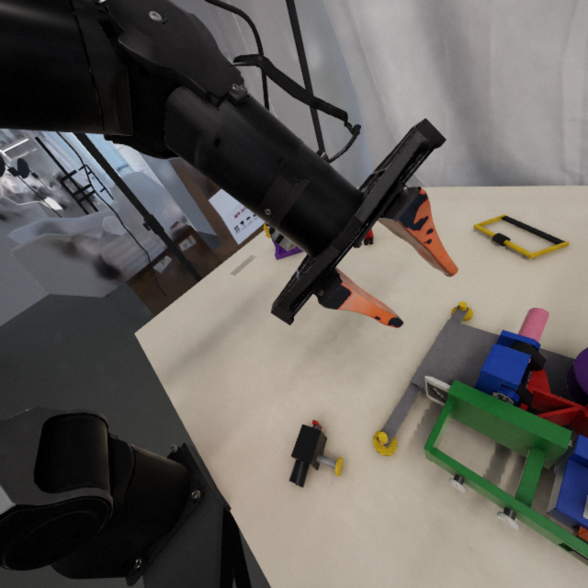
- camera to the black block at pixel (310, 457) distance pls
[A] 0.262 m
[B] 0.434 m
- [A]
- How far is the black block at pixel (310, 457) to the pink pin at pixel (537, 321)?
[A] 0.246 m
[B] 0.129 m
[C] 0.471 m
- [A]
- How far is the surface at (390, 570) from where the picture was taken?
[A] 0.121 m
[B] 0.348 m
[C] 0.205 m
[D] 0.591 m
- [C]
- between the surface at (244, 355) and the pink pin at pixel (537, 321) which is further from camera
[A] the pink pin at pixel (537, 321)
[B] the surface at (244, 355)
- [B]
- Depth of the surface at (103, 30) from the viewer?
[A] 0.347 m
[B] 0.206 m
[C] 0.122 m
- [C]
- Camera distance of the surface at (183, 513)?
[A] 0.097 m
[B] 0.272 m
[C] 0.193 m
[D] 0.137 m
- [B]
